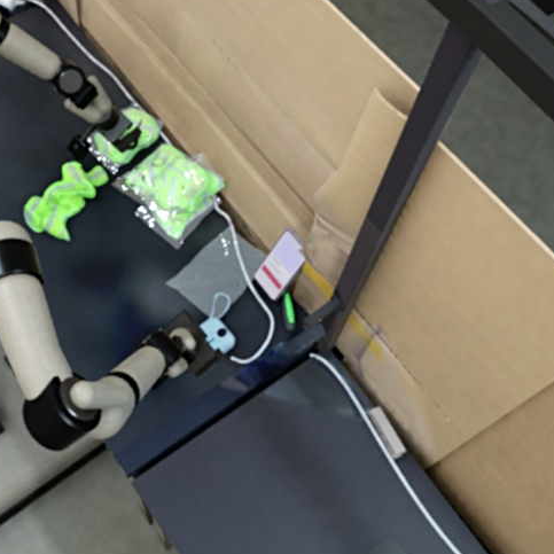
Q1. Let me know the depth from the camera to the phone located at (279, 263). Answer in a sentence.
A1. The z-distance from the camera to the phone located at (279, 263) is 5.1 ft.

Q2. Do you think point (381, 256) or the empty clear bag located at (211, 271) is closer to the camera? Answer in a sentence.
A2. Measured from the camera, the closer of point (381, 256) and the empty clear bag located at (211, 271) is point (381, 256).

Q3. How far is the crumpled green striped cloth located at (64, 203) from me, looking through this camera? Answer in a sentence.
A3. The distance from the camera to the crumpled green striped cloth located at (64, 203) is 5.3 ft.

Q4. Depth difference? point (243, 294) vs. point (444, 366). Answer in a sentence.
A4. Subtracting the depth of point (444, 366) from that of point (243, 294) gives 1.1 ft.

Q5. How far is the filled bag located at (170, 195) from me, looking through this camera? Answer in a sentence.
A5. Seen from the camera, the filled bag located at (170, 195) lies at a depth of 5.1 ft.

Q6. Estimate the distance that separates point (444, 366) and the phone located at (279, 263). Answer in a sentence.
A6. The vector from point (444, 366) to the phone located at (279, 263) has a length of 1.4 ft.

